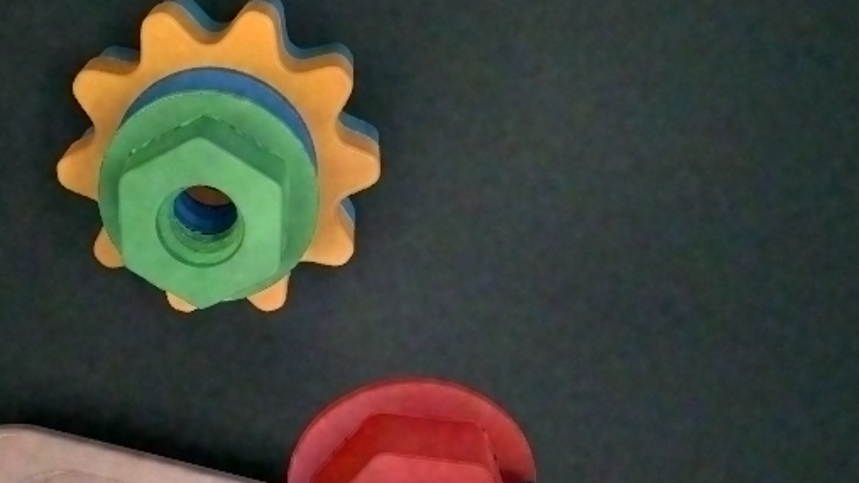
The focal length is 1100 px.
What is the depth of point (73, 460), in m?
0.223
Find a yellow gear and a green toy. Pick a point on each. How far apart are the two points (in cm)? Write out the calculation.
Yellow gear: at (315, 100), depth ≈ 17.8 cm
Green toy: at (227, 262), depth ≈ 16.4 cm
Gap across the image ≈ 3.1 cm
Depth gap = 17.8 - 16.4 = 1.4 cm
Total distance = √(gap across the image² + depth gap²) = √(3.1² + 1.4²) = 3.4 cm
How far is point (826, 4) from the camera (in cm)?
18.8
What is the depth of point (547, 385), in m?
0.226
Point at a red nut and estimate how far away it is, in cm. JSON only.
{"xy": [450, 456], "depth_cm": 13.8}
